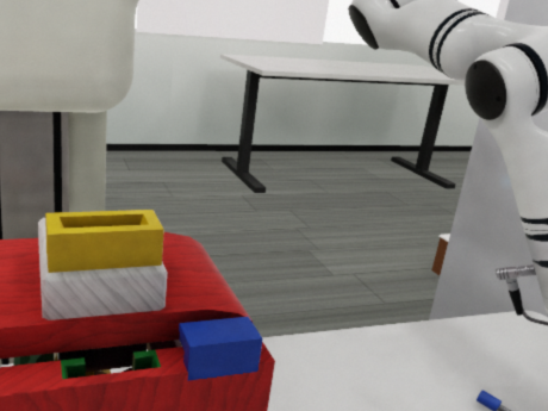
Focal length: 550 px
Tell me if the surface at (416, 334) is beyond 900 mm from the camera. Answer yes or no.
Answer:
No
From the camera, how far is the surface at (455, 306)? Tell me briefly.
Answer:
Looks like 944 mm.
What's farther from the viewpoint: the surface at (7, 383) or the linchpin seen at (486, 400)? Tell me briefly.
Answer:
Farther: the linchpin seen at (486, 400)
depth from camera for the surface at (41, 117)
Tell me briefly.
Answer:
About 645 mm.
Can you measure the linchpin seen at (486, 400) to the surface at (68, 307)? Tell me briefly.
Answer:
They're about 479 mm apart.
